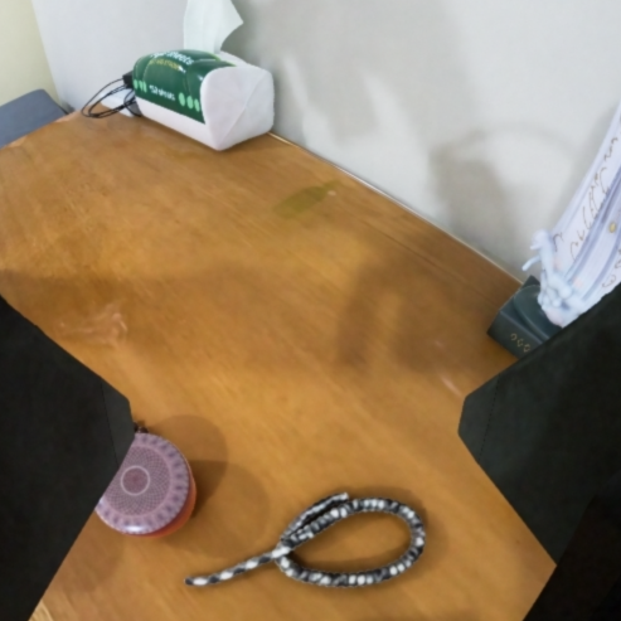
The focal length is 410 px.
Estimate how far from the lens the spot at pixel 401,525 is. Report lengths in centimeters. 23.3 cm
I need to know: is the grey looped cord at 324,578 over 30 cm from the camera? no
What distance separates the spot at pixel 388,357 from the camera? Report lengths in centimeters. 31.4 cm
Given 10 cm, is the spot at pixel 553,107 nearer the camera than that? no
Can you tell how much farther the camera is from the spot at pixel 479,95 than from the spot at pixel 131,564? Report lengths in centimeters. 10.2 cm
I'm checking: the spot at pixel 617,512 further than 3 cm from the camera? no
